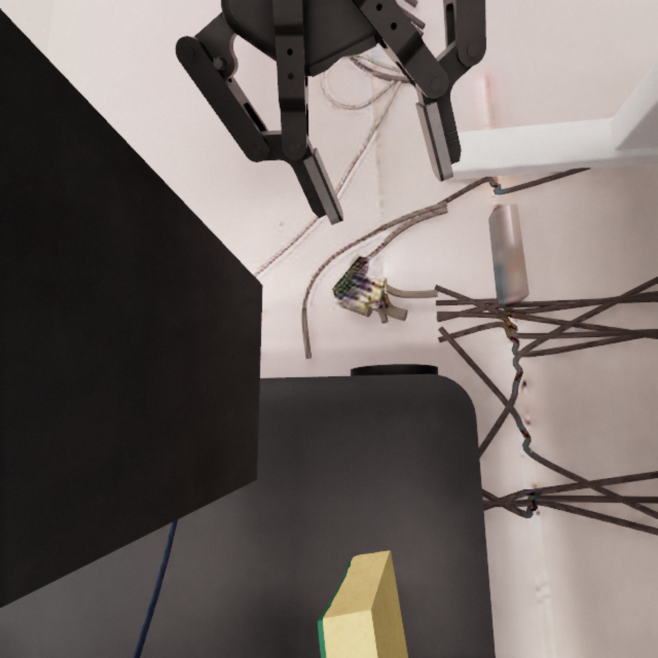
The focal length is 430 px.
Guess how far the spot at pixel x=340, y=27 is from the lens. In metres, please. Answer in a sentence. Its depth is about 0.183 m.
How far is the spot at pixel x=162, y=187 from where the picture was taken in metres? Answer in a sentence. That's 0.177 m.
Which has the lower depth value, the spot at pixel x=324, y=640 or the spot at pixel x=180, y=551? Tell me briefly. Closer: the spot at pixel x=324, y=640
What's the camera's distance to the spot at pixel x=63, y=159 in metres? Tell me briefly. 0.122 m, roughly.
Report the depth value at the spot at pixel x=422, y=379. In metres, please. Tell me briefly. Depth: 0.504 m.
